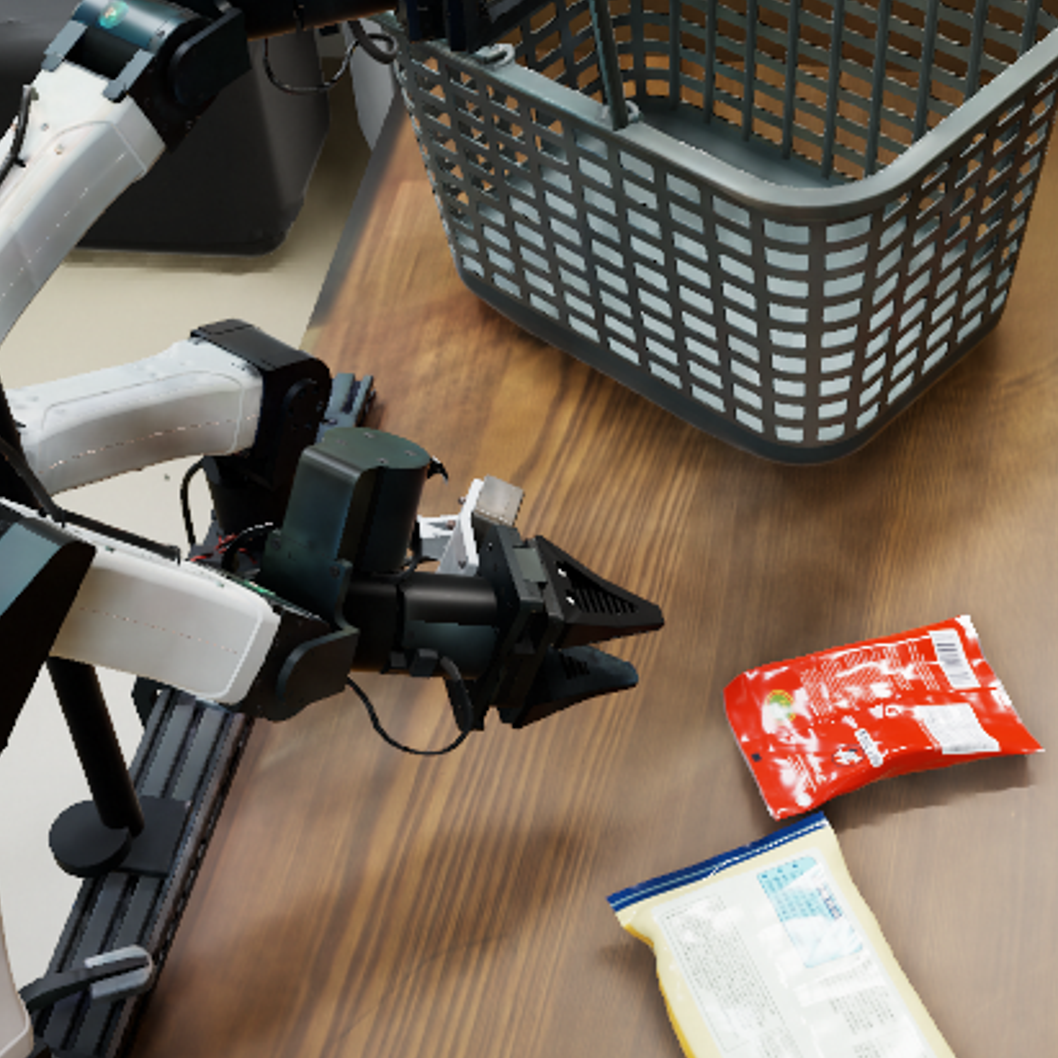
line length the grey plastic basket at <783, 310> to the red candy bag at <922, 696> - 0.34 metres
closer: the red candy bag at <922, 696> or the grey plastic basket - the red candy bag
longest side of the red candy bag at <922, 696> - 0.16 metres
